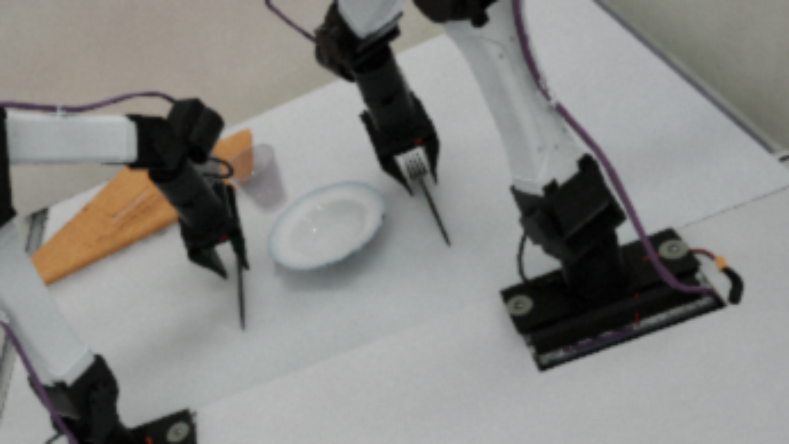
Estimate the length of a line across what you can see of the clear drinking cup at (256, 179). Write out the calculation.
Physical size ≈ 11.3 cm
Edge pixels: (246, 148), (268, 215)
Size in the image = √((268 - 246)² + (215 - 148)²) = 71 px
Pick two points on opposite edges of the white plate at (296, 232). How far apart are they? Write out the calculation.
Physical size ≈ 18.1 cm
Edge pixels: (270, 254), (384, 197)
Size in the image = √((384 - 270)² + (254 - 197)²) = 127 px
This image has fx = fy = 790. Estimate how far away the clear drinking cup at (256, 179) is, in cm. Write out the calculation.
Depth = focal length × physical size / size in the image = 790 × 11.3 / 71 = 125.7 cm
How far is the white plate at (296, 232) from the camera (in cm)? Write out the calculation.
Depth = focal length × physical size / size in the image = 790 × 18.1 / 127 = 112.6 cm
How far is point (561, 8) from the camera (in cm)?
135.2
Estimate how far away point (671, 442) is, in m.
0.72
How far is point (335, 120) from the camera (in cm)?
139.1
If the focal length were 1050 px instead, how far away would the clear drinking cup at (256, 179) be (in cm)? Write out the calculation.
Depth = focal length × physical size / size in the image = 1050 × 11.3 / 71 = 167.1 cm
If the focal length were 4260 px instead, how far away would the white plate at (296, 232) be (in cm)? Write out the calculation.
Depth = focal length × physical size / size in the image = 4260 × 18.1 / 127 = 607.1 cm
